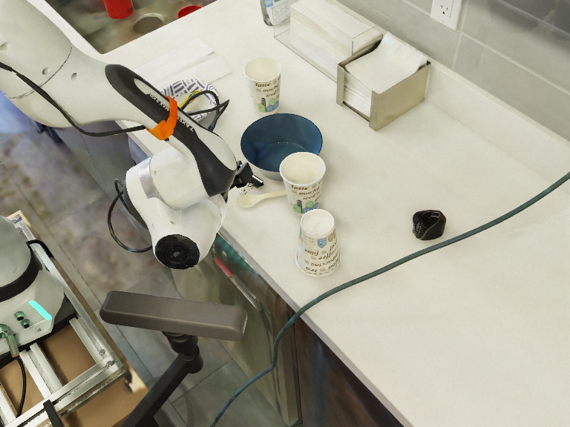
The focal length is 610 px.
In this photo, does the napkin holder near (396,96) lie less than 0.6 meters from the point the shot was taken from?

No.

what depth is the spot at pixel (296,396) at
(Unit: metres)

1.6 meters.

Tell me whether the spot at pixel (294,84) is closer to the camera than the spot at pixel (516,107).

No.

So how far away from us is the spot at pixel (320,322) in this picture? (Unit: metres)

1.1 meters.

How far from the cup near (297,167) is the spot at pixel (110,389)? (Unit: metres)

0.6 meters.

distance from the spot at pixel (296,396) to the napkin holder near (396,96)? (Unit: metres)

0.8 meters.

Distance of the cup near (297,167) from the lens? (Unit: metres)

1.2 meters.

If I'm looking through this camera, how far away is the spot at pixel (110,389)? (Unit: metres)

1.2 meters.

